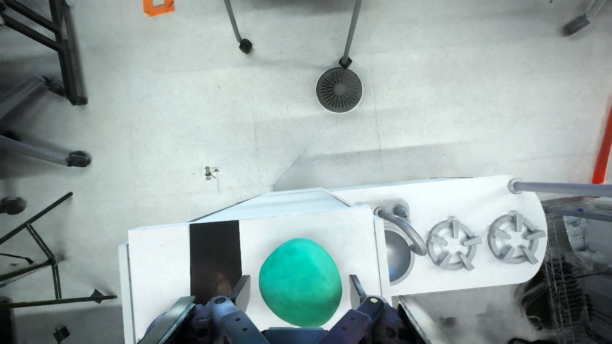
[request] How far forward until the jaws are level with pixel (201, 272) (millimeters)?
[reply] 14 mm
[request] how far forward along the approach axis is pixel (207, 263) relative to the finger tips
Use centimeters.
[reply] 1.4 cm
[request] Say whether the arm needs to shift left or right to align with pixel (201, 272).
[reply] left
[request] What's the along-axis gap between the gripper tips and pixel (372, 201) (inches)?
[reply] 15.4 in
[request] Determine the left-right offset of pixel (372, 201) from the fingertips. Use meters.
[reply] right 0.188 m
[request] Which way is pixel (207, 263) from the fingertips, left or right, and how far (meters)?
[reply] left 0.089 m
